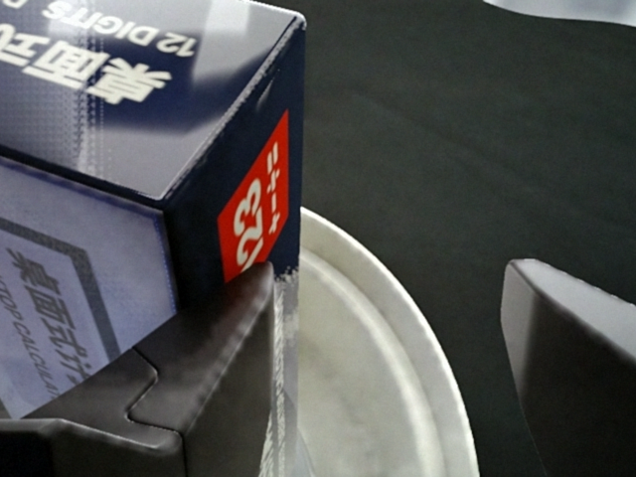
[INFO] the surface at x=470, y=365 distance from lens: 271 millimetres.
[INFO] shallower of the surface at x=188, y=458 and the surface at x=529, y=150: The surface at x=188, y=458.
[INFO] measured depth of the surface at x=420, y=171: 331 millimetres.
